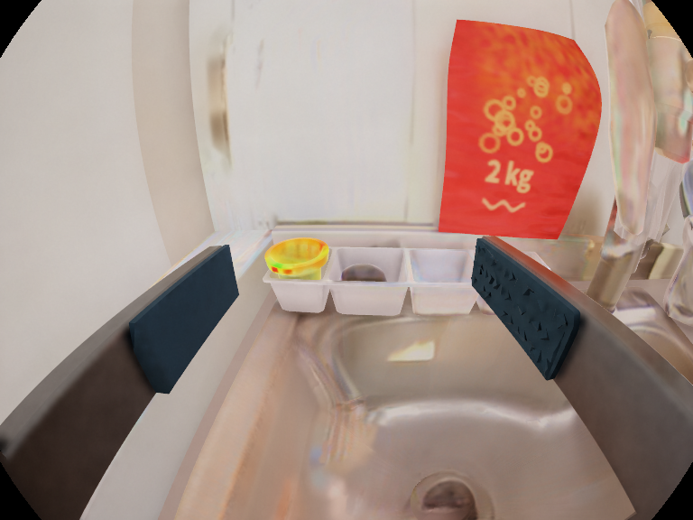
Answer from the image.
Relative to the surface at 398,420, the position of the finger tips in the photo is higher.
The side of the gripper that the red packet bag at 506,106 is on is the right.
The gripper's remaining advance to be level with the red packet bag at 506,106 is 155 millimetres.
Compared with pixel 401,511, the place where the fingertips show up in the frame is higher.
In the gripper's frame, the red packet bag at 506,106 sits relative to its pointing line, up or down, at 100 millimetres up.
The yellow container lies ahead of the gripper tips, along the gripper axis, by 189 millimetres.
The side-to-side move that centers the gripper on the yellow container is 53 millimetres to the left.
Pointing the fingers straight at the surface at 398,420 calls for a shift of 66 millimetres to the right and 287 millimetres down.
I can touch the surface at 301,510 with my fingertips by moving 52 millimetres to the left, 299 millimetres down and 15 millimetres forward.
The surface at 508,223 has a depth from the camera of 275 millimetres.
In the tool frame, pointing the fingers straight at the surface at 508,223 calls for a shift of 178 millimetres to the right and 22 millimetres down.
